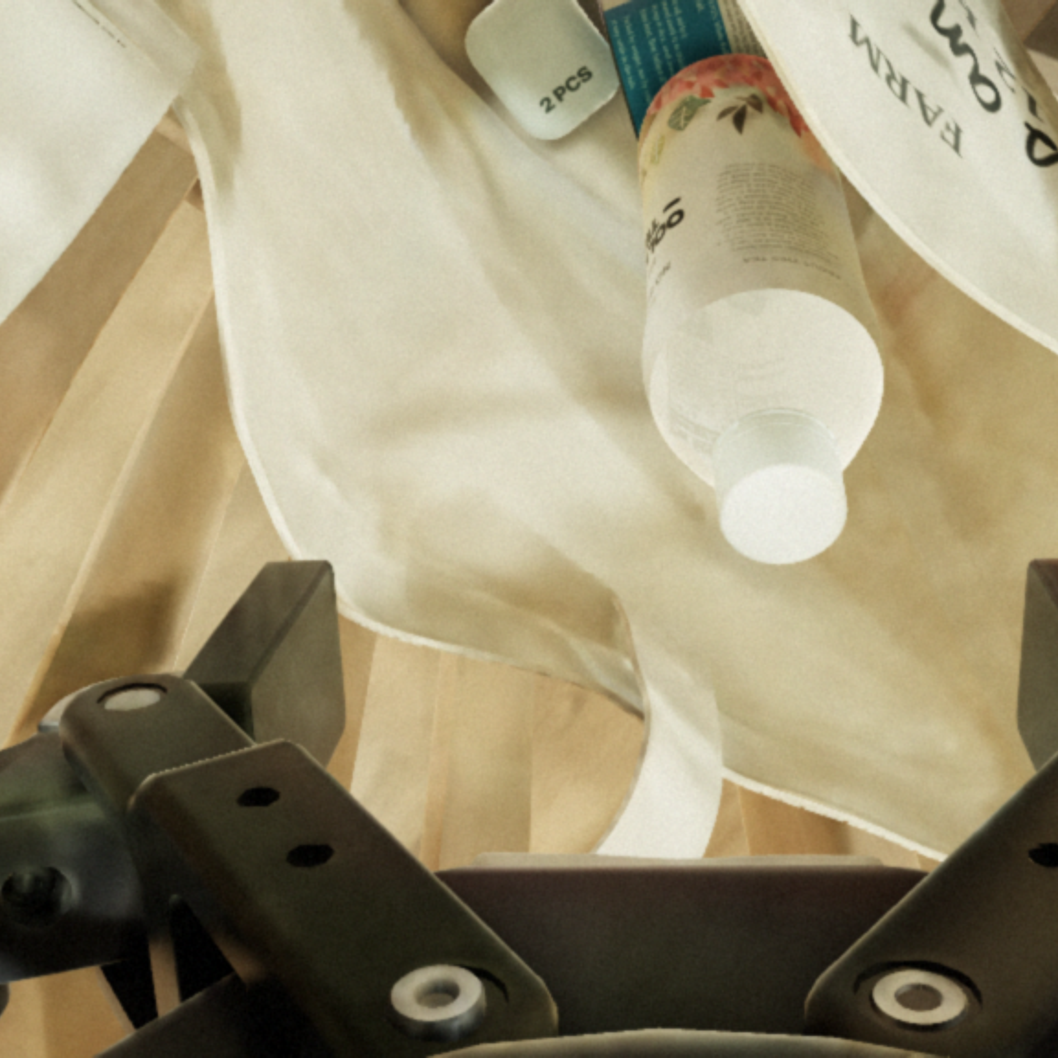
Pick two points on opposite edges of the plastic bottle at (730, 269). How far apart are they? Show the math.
Actual span ≈ 5.9 cm
Opposite edges: (646, 280), (857, 253)
Apparent span = √((857 − 646)² + (280 − 253)²) = 213 px
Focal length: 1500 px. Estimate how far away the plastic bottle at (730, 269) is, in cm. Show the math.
Distance = focal length × actual span ÷ apparent span = 1500 × 5.9 ÷ 213 = 41.5 cm
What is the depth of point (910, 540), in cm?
42.7
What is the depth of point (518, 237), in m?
0.481
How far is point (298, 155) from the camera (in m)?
0.341
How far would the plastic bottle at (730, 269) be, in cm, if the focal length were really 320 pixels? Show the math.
Distance = focal length × actual span ÷ apparent span = 320 × 5.9 ÷ 213 = 8.9 cm
